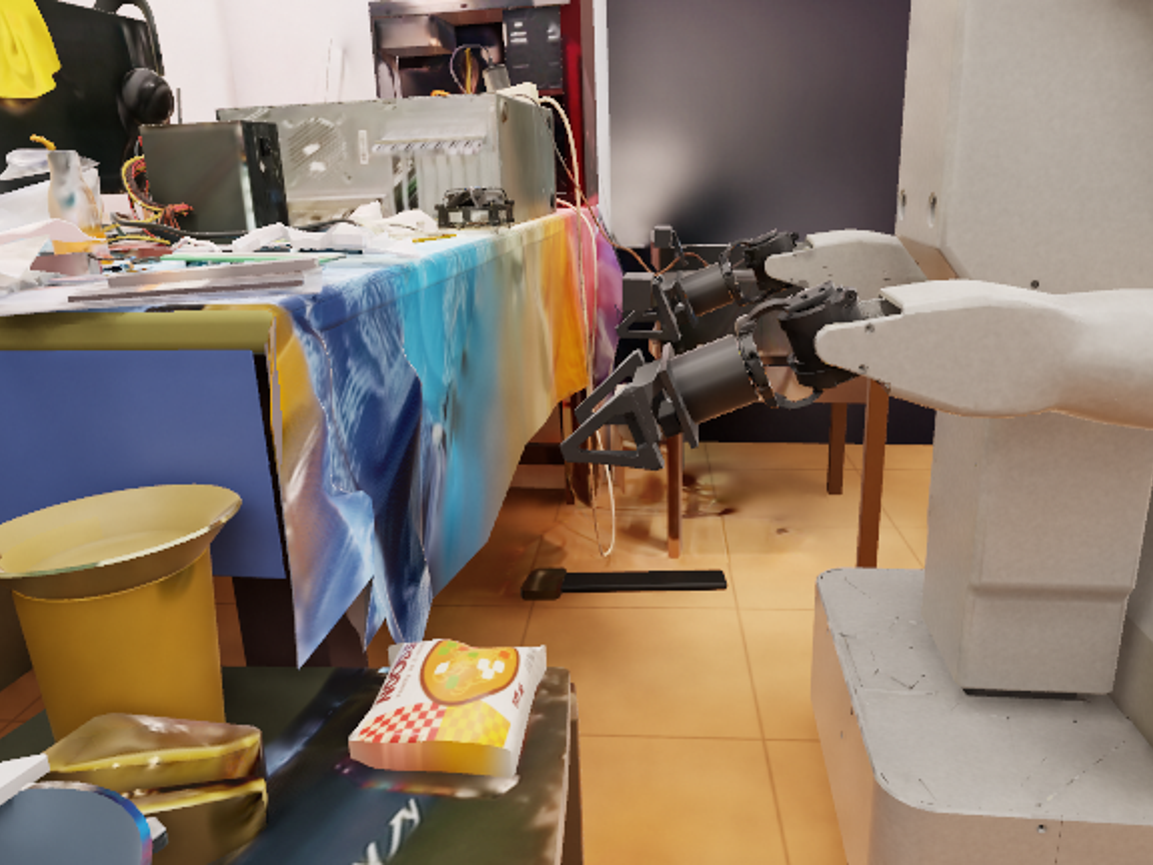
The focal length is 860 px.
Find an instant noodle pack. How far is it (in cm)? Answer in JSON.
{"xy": [467, 727], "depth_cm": 54.9}
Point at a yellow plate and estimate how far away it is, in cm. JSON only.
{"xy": [97, 541], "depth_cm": 57.6}
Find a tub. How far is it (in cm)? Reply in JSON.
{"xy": [161, 621], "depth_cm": 51.4}
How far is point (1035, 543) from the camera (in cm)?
85.4
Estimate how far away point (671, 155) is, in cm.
244.0
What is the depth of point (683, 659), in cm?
149.3
